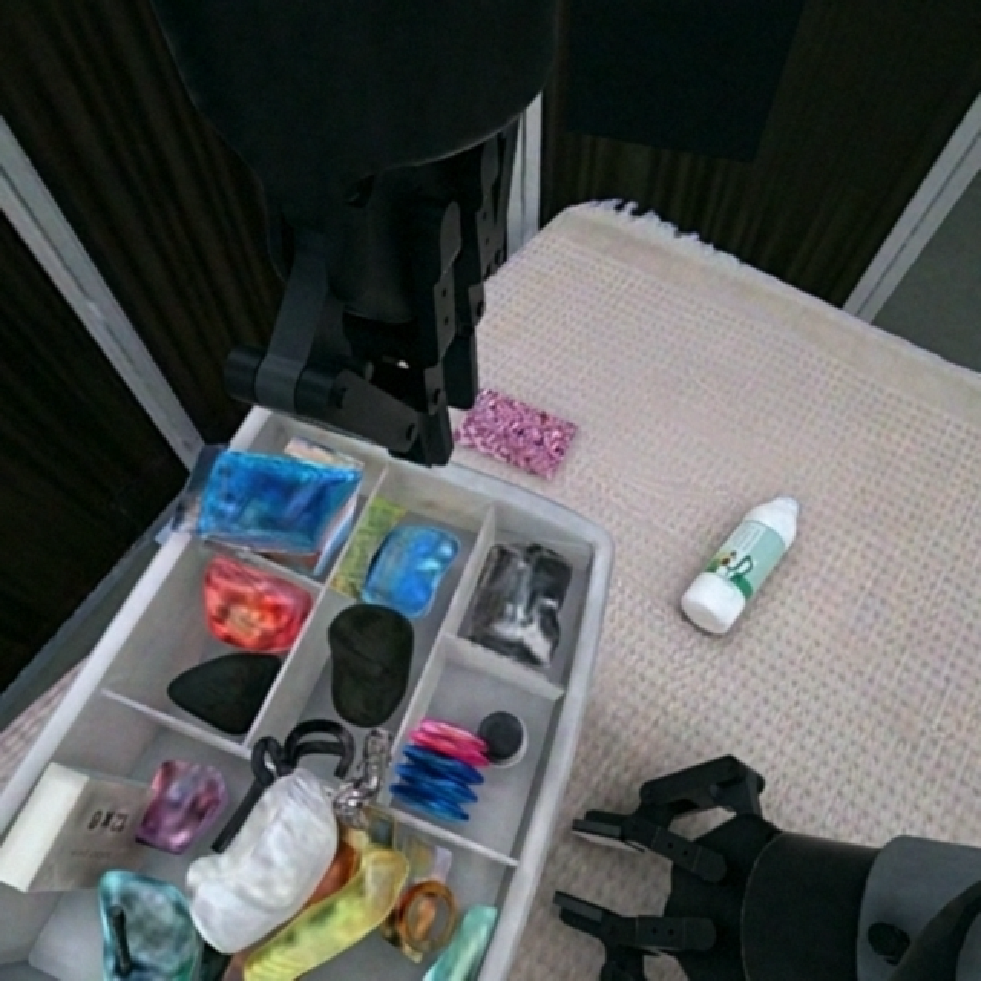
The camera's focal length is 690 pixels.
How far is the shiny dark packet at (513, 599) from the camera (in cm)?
27.8
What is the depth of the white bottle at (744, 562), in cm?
45.6
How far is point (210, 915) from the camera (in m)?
0.189
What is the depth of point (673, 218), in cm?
85.2
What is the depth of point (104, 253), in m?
0.768
